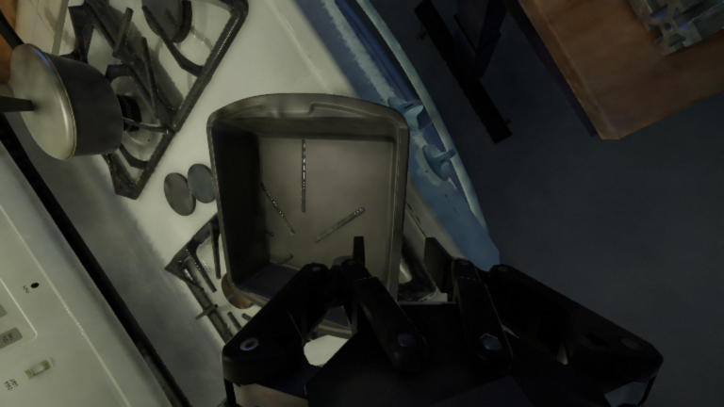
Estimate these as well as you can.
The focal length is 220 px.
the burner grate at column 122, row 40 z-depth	0.330 m
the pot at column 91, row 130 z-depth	0.343 m
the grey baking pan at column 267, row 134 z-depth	0.265 m
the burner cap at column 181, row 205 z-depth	0.406 m
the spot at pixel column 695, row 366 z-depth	0.904 m
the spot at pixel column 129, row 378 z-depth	0.354 m
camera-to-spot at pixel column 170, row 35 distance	0.329 m
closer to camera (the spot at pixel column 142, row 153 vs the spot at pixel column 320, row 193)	the spot at pixel column 320, row 193
